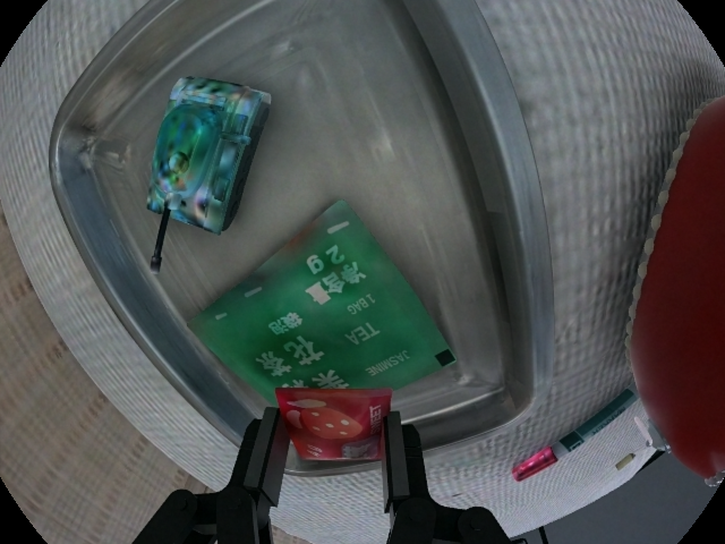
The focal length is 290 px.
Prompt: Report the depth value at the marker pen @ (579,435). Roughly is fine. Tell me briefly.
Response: Somewhere near 0.17 m.

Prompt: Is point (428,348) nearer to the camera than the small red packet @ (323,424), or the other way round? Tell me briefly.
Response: That would be the small red packet @ (323,424).

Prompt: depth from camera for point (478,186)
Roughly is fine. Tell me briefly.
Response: 0.09 m or so.

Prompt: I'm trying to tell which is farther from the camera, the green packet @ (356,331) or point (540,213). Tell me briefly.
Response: The more distant is the green packet @ (356,331).

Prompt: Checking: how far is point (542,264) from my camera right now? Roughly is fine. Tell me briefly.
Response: Around 0.09 m.

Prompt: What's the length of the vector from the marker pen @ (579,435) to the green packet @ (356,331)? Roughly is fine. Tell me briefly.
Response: Looks like 0.23 m.

